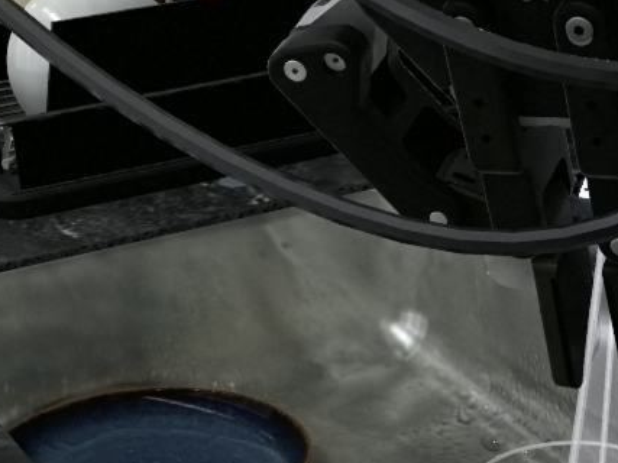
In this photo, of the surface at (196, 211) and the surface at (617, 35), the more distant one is the surface at (196, 211).
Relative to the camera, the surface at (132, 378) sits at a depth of 129 cm.
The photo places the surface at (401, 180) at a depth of 41 cm.
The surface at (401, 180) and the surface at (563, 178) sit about 4 cm from each other.
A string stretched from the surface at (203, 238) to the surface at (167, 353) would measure 9 cm.
